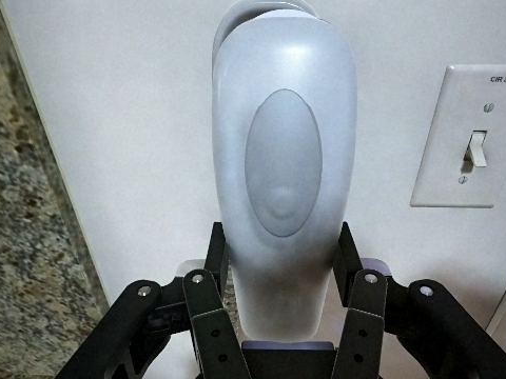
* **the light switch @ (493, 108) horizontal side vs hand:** right
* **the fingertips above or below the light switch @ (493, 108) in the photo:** below
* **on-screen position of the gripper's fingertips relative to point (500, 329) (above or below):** above
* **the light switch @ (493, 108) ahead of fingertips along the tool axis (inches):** 3.6
